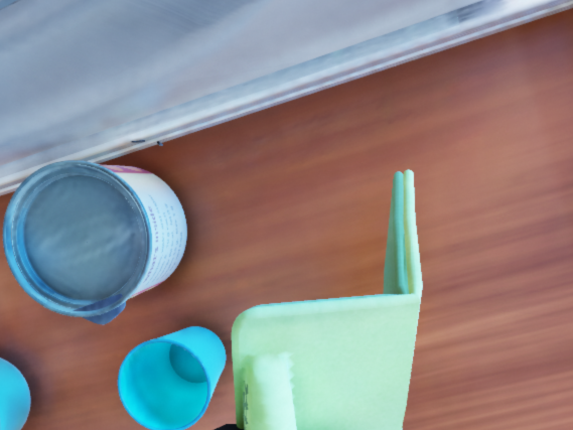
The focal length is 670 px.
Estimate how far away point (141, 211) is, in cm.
27.2
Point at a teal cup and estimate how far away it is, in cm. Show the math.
Pixel: (174, 386)
Endpoints: (121, 400), (224, 365)
Apparent span = sqrt((224 - 121)^2 + (400 - 365)^2) = 109 px
True span ≈ 5.2 cm
Distance = focal length * true span / apparent span = 670 * 5.2 / 109 = 32.0 cm
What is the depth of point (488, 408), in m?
0.32
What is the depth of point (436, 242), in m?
0.31
